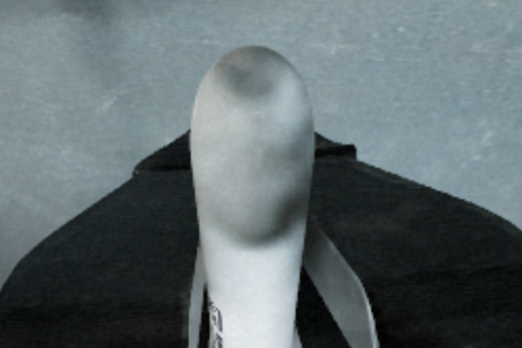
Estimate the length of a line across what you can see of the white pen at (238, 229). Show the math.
Physical span ≈ 1.1 cm
Edges: (199, 229), (305, 229)
Span in the image = 305 − 199 = 106 px
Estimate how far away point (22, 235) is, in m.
0.41
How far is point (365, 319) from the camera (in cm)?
7.7
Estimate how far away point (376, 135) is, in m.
0.30
